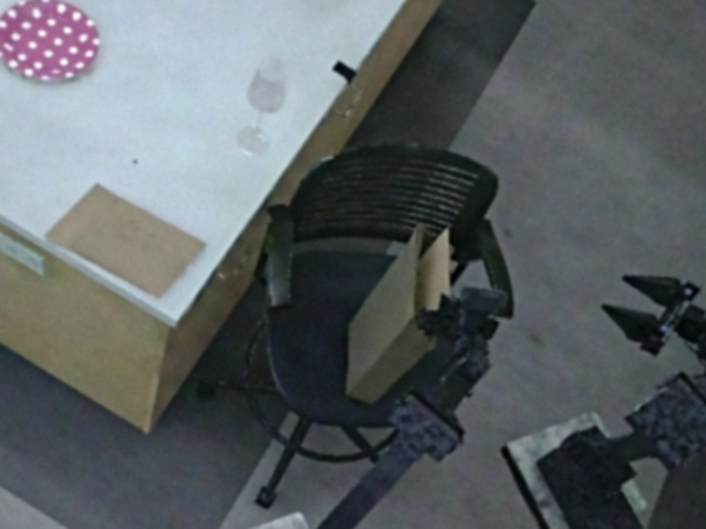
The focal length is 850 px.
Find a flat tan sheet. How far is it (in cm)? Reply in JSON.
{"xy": [161, 247], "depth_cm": 174.1}
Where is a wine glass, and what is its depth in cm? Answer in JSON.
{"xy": [272, 97], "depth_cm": 170.1}
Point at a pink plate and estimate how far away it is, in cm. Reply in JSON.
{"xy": [50, 44], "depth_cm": 188.5}
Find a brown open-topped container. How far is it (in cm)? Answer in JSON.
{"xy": [378, 358], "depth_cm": 187.2}
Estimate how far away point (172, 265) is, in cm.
173.1
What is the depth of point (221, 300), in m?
2.294
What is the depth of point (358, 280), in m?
2.193
